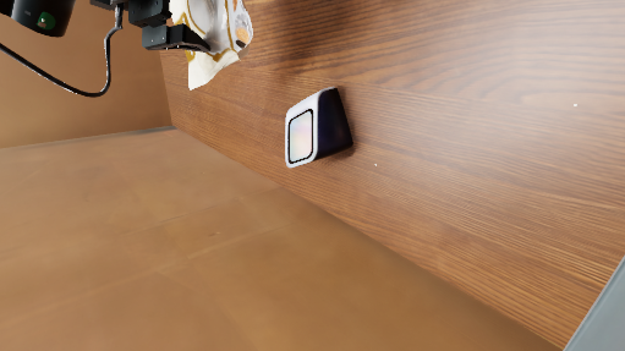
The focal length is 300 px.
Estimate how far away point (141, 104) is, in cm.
112.5
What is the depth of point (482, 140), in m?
0.360
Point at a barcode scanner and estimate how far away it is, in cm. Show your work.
Pixel: (318, 115)
Endpoints: (286, 135), (346, 116)
Size in the image = √((346 - 286)² + (135 - 116)²) = 63 px
Actual size ≈ 10.5 cm
Distance = focal length · actual size / size in the image = 300 · 10.5 / 63 = 50.0 cm
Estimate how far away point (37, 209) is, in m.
0.605
